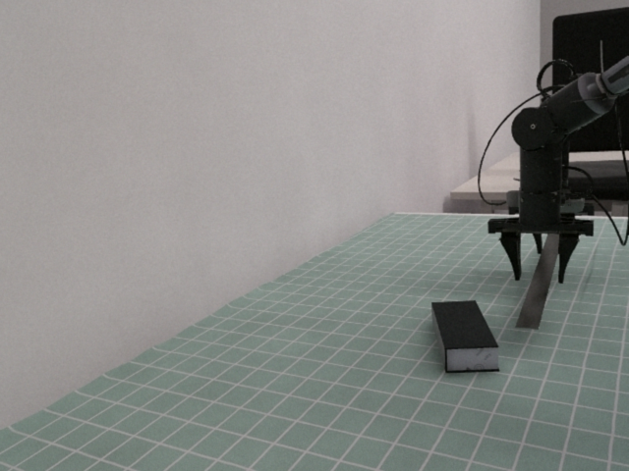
[request] How far does the camera sit from the ruler near <529, 310>?
[reply] 82.6 cm
[request] Camera distance of the spot at <163, 93>?
[reply] 90.1 cm
[request] Who's farther from the camera here, the spot at <42, 175> or the spot at <133, 309>?
[reply] the spot at <133, 309>
[request] What depth does the camera see the black glasses case near <459, 326> at?
[reply] 79.6 cm
[request] What's the 3D distance the spot at <374, 465> to the black glasses case near <459, 326>?
[reply] 28.3 cm
